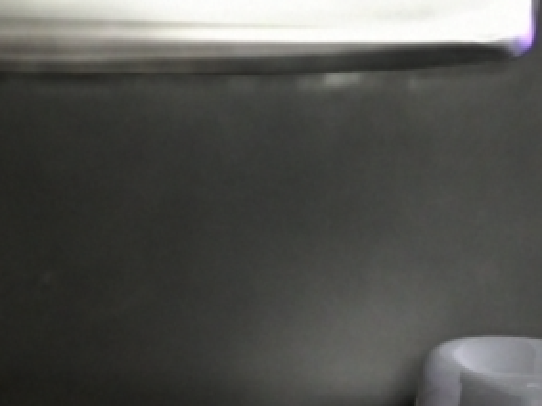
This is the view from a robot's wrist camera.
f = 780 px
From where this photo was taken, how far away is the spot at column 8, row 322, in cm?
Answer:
15.7
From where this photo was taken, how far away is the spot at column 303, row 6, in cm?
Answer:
15.4
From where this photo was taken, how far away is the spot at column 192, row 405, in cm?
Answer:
16.1
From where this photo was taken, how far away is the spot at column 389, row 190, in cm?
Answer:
16.2
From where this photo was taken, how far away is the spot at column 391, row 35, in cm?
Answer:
15.6
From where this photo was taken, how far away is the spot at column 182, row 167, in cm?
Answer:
15.8
